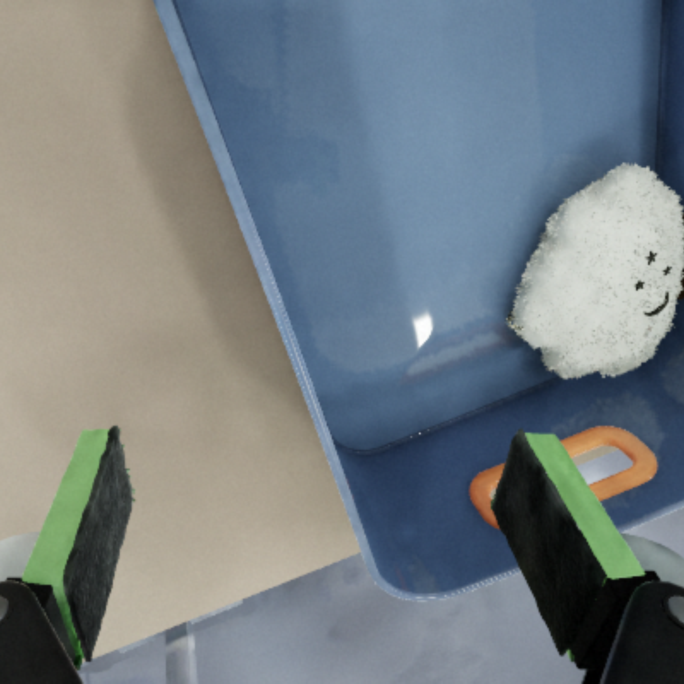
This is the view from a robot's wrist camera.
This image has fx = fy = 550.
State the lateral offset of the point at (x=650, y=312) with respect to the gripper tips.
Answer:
15.7 cm to the right, more or less.
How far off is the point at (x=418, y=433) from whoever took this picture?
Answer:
29.8 cm from the camera.
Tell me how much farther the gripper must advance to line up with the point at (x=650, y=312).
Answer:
Around 10.7 cm forward.
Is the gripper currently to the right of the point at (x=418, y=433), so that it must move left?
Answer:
No.
